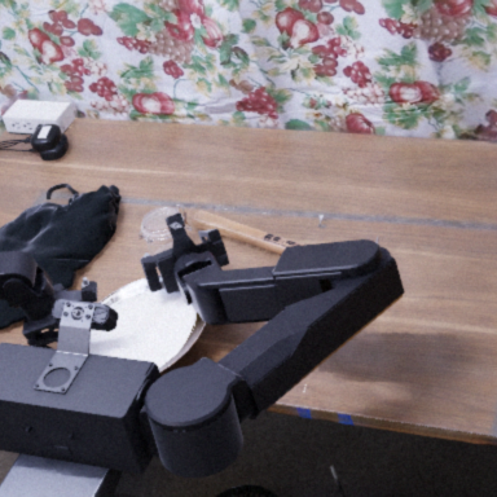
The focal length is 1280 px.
Prompt: Am I right that the black adapter at (42, 137) is wider than 0.04 m?
Response: yes

